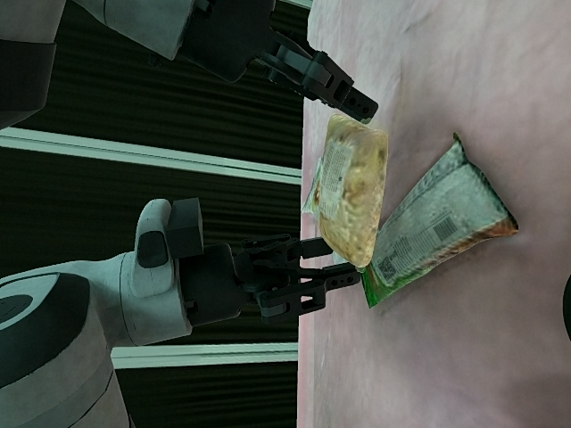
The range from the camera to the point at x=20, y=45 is 13.8 centimetres.
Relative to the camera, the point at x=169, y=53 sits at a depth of 23.1 centimetres.
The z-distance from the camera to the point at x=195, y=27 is 21.7 centimetres.
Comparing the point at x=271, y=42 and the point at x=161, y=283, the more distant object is the point at x=161, y=283.
